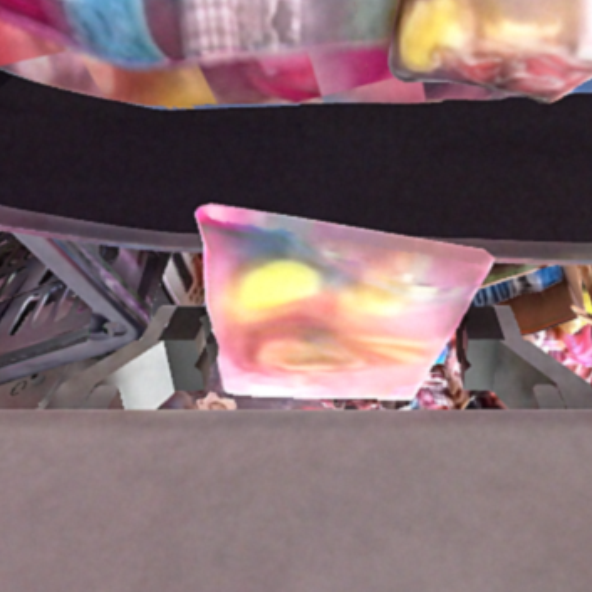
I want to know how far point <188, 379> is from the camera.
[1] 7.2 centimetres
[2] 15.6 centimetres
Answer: 2
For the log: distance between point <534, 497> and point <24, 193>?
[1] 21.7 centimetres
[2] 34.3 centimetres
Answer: 1
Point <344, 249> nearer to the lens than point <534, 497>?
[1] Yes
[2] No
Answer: 2
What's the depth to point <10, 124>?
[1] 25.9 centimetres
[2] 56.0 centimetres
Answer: 1
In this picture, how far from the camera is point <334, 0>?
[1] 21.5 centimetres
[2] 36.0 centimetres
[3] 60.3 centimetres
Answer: 1
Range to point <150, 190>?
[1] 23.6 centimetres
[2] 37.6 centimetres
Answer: 1
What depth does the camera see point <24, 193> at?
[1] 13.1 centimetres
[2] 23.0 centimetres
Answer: 2
